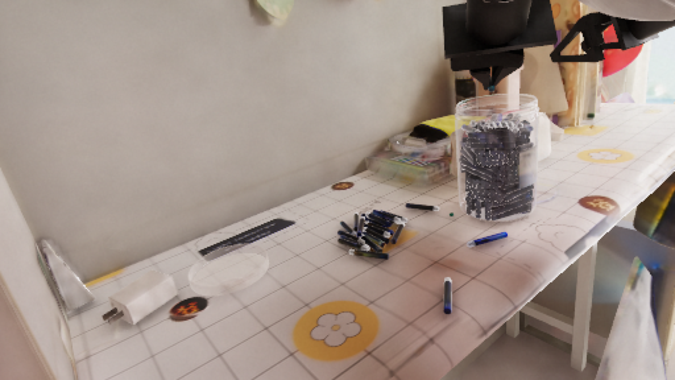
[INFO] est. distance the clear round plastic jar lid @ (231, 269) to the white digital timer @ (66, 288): 18 cm
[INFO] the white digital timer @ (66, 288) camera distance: 46 cm
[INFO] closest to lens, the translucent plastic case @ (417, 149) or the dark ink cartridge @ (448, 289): The dark ink cartridge
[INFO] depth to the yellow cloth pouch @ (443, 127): 75 cm
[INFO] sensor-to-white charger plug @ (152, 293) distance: 44 cm
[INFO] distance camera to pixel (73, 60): 47 cm
